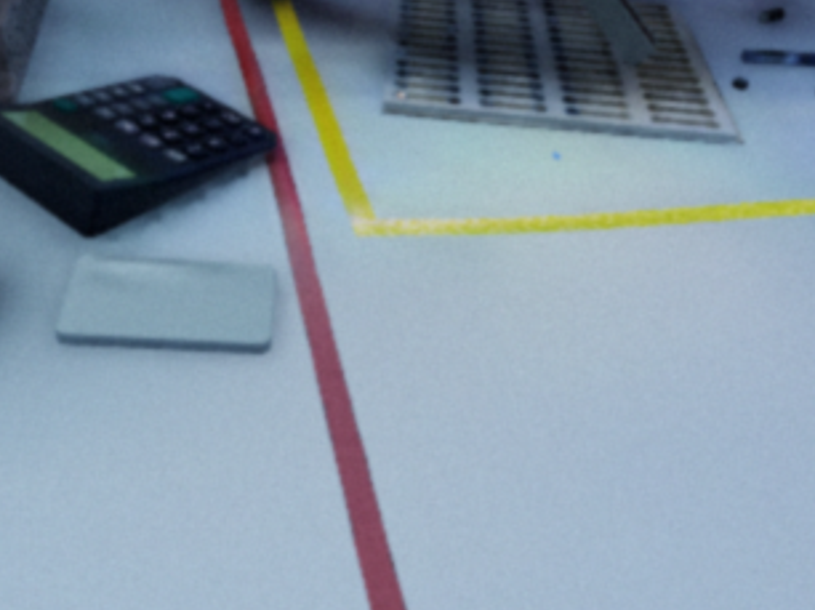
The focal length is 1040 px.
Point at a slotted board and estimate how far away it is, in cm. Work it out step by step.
Pixel: (451, 27)
Endpoints: (386, 46), (713, 76)
Size in the image = √((713 - 386)² + (76 - 46)²) = 328 px
Actual size ≈ 24.2 cm
Distance = focal length × actual size / size in the image = 1040 × 24.2 / 328 = 76.7 cm
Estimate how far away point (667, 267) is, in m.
0.584
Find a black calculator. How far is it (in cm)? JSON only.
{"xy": [86, 182], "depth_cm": 54.4}
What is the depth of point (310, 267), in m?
0.562
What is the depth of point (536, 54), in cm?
77.4
